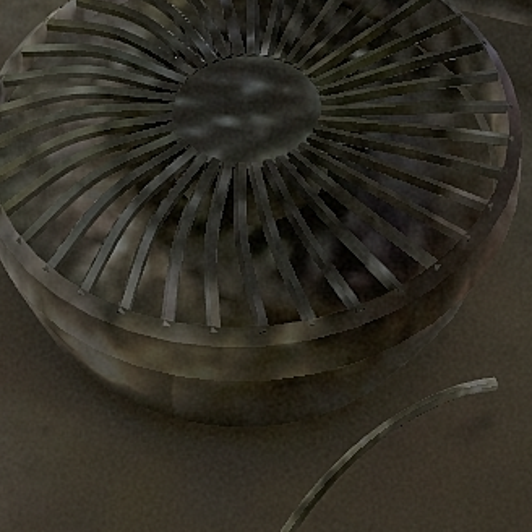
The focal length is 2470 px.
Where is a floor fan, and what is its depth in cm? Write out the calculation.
Location: (137, 193)
Opposite edges: (44, 327), (462, 14)
Span in pixels = sqrt((462 - 44)^2 + (327 - 14)^2) = 522 px
Physical span ≈ 20.8 cm
Depth = focal length * physical span / span in pixels = 2470 * 20.8 / 522 = 98.4 cm
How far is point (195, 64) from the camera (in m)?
0.949
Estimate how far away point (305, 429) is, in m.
0.946
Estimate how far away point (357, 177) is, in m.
0.904
